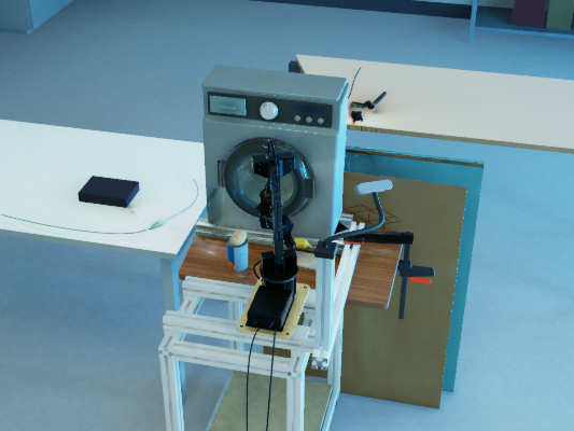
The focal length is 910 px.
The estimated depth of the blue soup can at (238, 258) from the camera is 8.4 feet.
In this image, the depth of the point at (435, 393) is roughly 10.3 feet.
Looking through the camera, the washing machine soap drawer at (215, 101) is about 8.2 feet away.
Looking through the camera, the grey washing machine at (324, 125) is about 8.1 feet away.
